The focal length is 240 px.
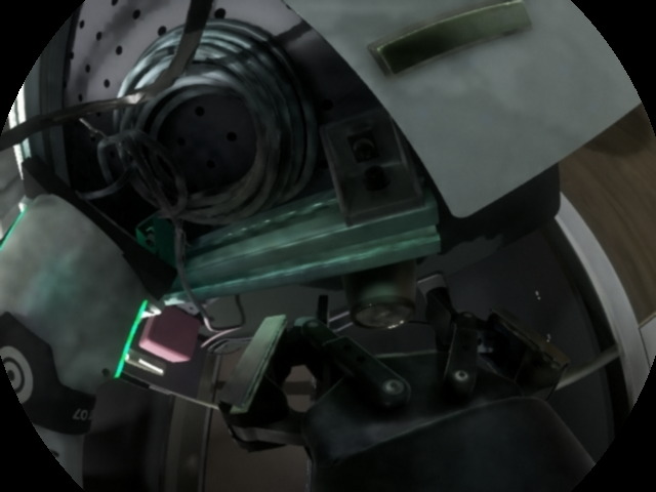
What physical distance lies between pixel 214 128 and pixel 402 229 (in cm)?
11.8

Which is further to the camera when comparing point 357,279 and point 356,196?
point 357,279

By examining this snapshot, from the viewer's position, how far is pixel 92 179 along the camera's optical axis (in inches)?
5.18

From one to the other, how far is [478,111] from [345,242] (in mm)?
88

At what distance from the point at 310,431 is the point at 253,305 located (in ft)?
0.812

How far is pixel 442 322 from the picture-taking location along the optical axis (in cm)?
13.1

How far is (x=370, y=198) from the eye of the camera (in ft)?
0.366

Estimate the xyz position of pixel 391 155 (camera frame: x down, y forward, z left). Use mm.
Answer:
(-49, 120, -34)

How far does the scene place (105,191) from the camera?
0.106 meters

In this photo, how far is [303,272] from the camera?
14.6 cm

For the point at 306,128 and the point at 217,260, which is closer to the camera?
the point at 306,128

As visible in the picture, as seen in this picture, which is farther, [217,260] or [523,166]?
[217,260]

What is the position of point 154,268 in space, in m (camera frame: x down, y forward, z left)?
(0.016, 0.143, 0.128)

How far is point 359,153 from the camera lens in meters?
0.110

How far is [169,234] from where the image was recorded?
0.553ft

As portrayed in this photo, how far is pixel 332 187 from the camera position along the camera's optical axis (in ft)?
0.474

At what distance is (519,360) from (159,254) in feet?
0.818
